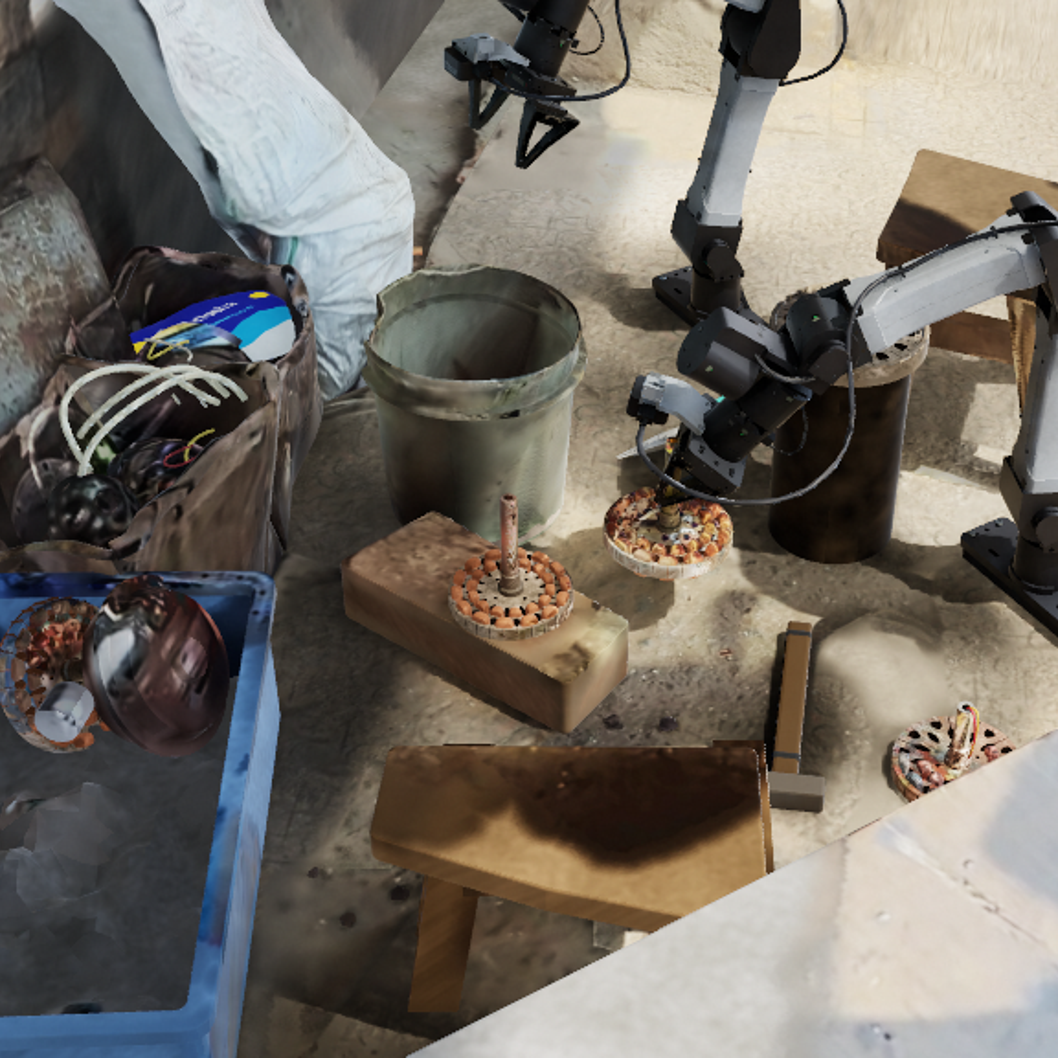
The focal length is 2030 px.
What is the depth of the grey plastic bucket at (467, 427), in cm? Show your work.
True size ≈ 21.9 cm
Edge pixels: (365, 382), (571, 416)
Size in the image = √((571 - 365)² + (416 - 382)²) = 209 px
Depth = focal length × true size / size in the image = 2030 × 21.9 / 209 = 212.7 cm
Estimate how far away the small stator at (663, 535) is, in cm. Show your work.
True size ≈ 13.2 cm
Edge pixels: (604, 522), (728, 551)
Size in the image = √((728 - 604)² + (551 - 522)²) = 127 px
Depth = focal length × true size / size in the image = 2030 × 13.2 / 127 = 211.0 cm
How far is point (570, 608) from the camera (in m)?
2.020
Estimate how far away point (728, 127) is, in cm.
238.5
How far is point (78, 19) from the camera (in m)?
2.098
